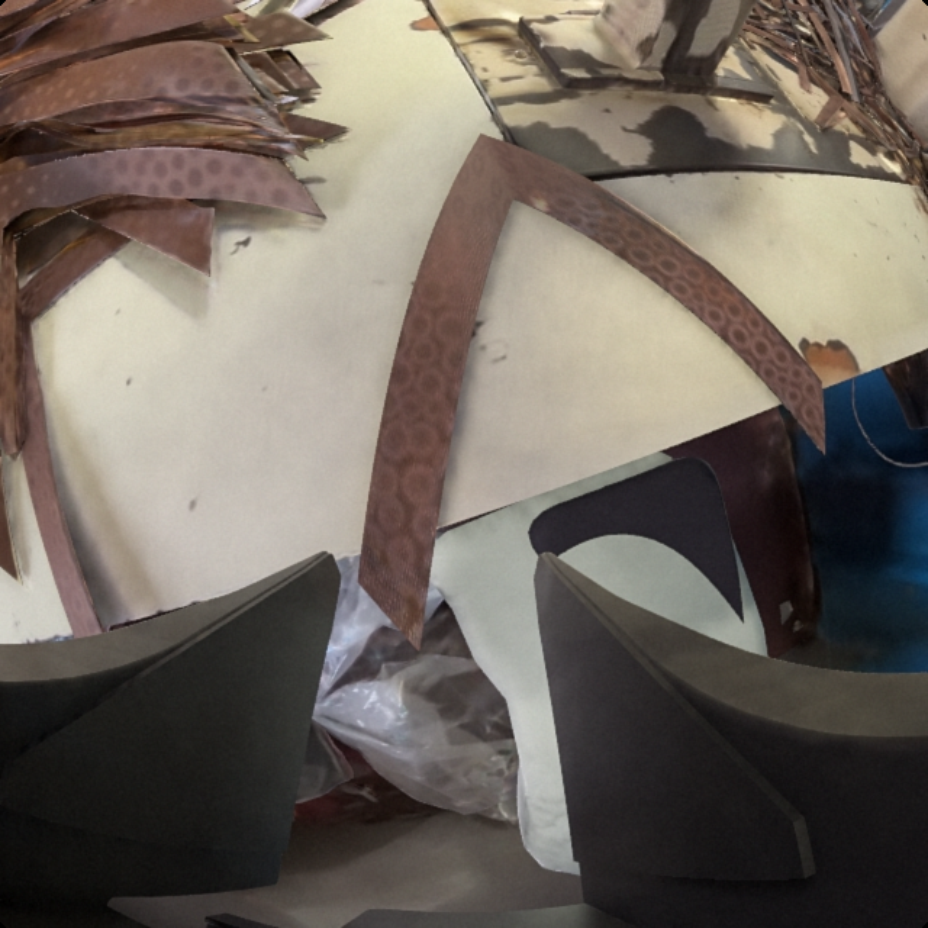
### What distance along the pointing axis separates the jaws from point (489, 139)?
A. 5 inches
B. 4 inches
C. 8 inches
A. 5 inches

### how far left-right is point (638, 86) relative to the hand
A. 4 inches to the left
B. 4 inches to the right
B. 4 inches to the right

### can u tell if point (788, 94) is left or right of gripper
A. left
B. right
B. right

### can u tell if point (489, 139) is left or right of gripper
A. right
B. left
A. right

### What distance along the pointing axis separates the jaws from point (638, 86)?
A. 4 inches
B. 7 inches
B. 7 inches

